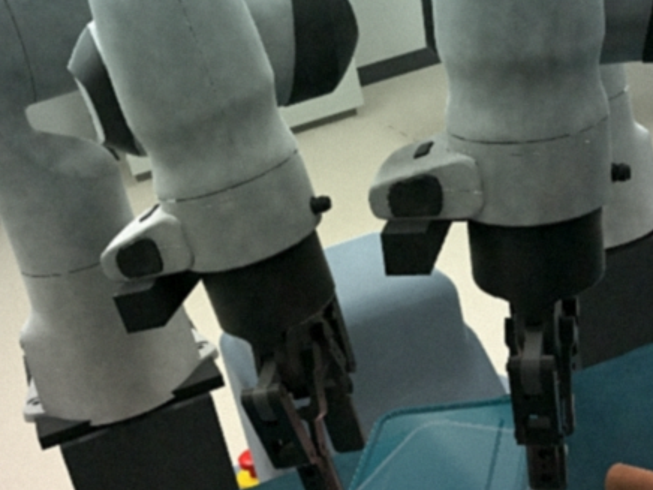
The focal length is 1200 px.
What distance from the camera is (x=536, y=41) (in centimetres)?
58.7

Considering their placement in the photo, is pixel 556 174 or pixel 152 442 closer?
pixel 556 174

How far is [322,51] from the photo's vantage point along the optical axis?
0.749m

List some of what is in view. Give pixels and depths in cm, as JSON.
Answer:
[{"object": "teal lid", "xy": [478, 453], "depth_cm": 74.4}]

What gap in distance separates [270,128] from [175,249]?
0.089 meters

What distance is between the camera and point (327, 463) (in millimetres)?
730

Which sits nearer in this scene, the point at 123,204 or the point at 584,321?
the point at 123,204

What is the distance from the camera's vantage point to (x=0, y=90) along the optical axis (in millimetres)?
966

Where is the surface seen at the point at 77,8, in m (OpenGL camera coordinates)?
(-0.201, 0.191, -0.972)

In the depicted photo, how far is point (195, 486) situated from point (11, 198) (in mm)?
311

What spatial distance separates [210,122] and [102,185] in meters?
0.394

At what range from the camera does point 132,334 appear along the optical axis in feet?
3.466

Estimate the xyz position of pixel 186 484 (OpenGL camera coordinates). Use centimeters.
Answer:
(-12.8, -21.9, -109.6)

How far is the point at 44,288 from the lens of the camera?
103.7cm

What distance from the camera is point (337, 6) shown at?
2.460 ft

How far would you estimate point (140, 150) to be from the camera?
2.343ft

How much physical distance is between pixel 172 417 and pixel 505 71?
581 millimetres
